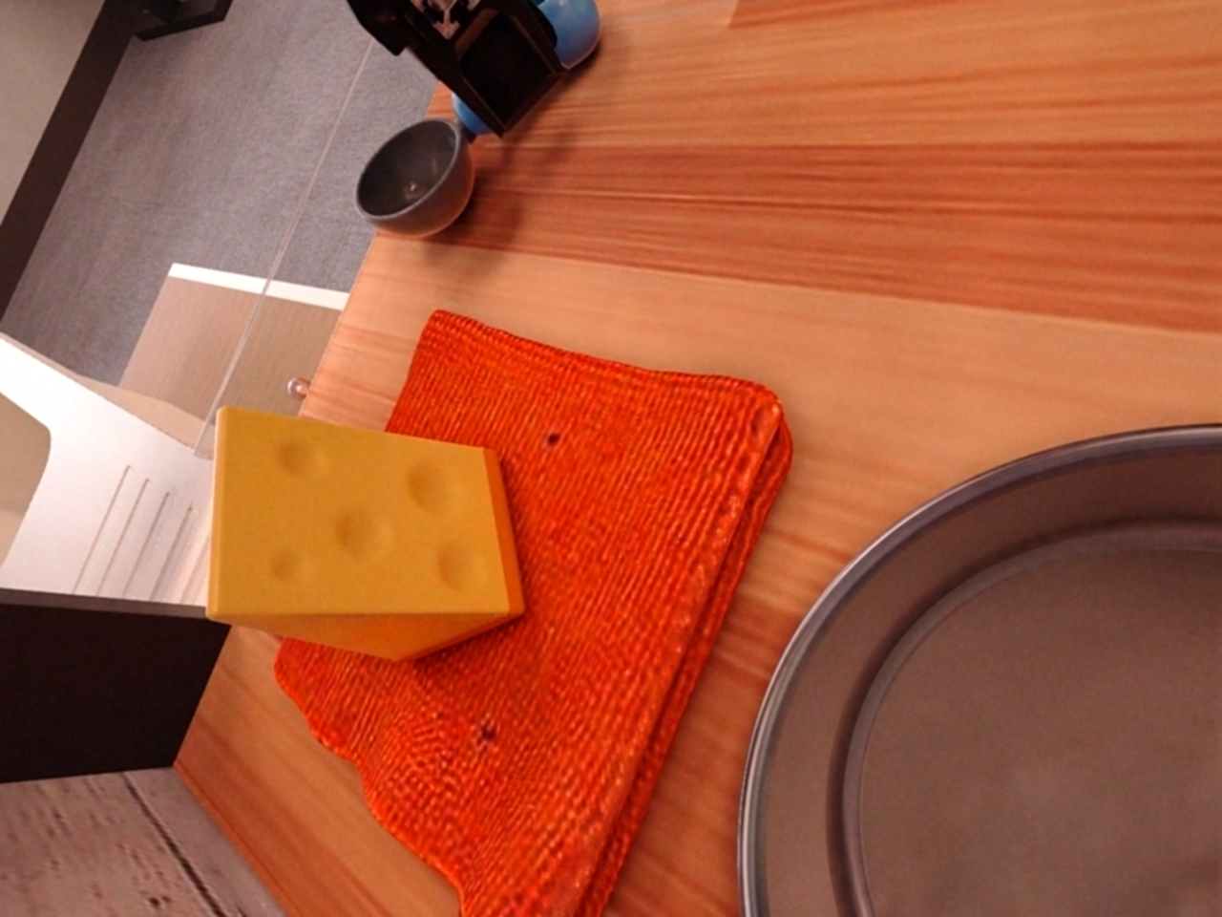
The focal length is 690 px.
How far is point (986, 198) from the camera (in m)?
0.121
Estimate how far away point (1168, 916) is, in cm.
8.5
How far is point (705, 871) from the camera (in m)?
0.116
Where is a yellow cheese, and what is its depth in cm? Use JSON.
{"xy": [373, 573], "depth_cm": 12.2}
